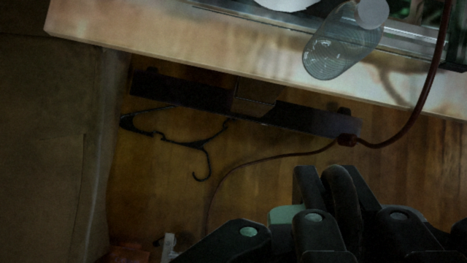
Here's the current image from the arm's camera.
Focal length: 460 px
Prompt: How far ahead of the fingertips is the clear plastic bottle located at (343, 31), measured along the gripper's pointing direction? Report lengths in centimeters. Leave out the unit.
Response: 31.3

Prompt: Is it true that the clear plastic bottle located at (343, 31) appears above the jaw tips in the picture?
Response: yes

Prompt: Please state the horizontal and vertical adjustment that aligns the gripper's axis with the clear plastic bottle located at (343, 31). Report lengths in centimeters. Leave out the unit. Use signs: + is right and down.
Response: +7.6, -1.9

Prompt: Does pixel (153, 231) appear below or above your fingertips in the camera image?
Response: below

